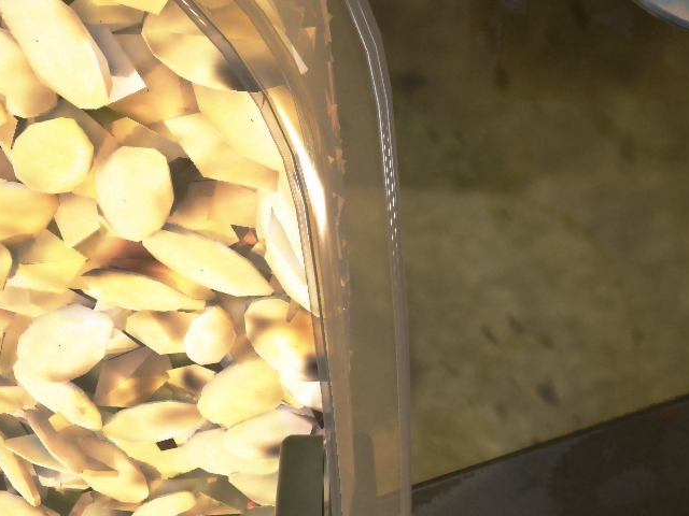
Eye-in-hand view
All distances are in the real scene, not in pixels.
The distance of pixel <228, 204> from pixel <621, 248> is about 0.171 metres.
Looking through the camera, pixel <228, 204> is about 0.110 metres away.
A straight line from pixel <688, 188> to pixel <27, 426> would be 0.184 metres long.
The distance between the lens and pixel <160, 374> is 0.136 metres.
